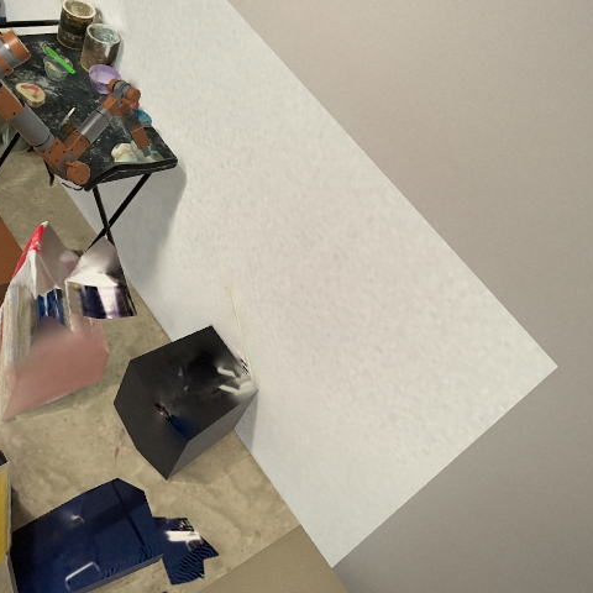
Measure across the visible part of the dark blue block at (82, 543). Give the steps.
Actual size ≈ 47.9 cm
Edges: (9, 575), (151, 513)
Apparent size = √((151 − 9)² + (575 − 513)²) = 155 px
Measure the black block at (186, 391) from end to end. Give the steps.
Actual size ≈ 48.8 cm
Edges: (128, 434), (234, 357)
Apparent size = √((234 − 128)² + (434 − 357)²) = 131 px
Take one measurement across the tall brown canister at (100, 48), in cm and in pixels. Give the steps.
Actual size ≈ 15.8 cm
Edges: (97, 64), (105, 24)
Apparent size = √((105 − 97)² + (64 − 24)²) = 41 px
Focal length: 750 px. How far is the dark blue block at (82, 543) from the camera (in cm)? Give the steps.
Distance = focal length × actual size ÷ apparent size = 750 × 47.9 ÷ 155 = 231.8 cm
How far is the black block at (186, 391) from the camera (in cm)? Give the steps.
Distance = focal length × actual size ÷ apparent size = 750 × 48.8 ÷ 131 = 279.4 cm
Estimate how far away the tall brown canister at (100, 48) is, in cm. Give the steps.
Distance = focal length × actual size ÷ apparent size = 750 × 15.8 ÷ 41 = 289.0 cm
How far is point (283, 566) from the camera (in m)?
2.76
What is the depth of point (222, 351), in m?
2.87
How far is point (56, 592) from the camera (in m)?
2.33
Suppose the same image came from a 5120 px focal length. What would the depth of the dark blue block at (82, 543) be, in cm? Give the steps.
Distance = focal length × actual size ÷ apparent size = 5120 × 47.9 ÷ 155 = 1582.2 cm
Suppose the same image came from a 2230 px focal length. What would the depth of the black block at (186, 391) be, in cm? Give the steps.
Distance = focal length × actual size ÷ apparent size = 2230 × 48.8 ÷ 131 = 830.7 cm
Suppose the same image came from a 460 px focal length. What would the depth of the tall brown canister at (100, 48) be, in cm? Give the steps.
Distance = focal length × actual size ÷ apparent size = 460 × 15.8 ÷ 41 = 177.3 cm
